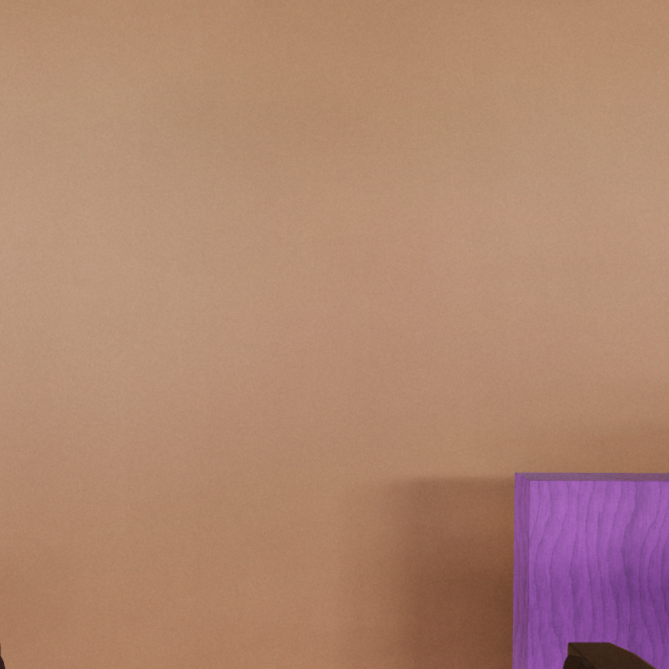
The scene depth at the surface at <41, 584> is 37.8 cm.
The scene depth at the surface at <476, 208> is 39.5 cm.
The scene depth at the surface at <642, 282> is 40.0 cm.
The scene depth at the surface at <64, 527> is 37.9 cm.
The scene depth at the surface at <246, 612> is 38.5 cm.
The scene depth at the surface at <462, 154> is 39.4 cm.
